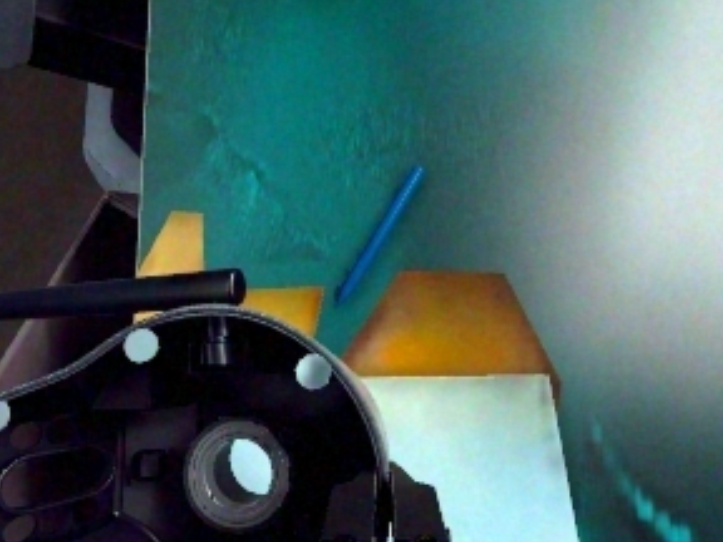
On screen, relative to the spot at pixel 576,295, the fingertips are lower.
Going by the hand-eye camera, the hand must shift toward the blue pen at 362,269 up.
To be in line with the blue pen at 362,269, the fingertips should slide 1.3 cm to the left.
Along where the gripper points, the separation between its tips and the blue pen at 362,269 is 13.4 cm.
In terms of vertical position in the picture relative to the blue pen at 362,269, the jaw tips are further down.
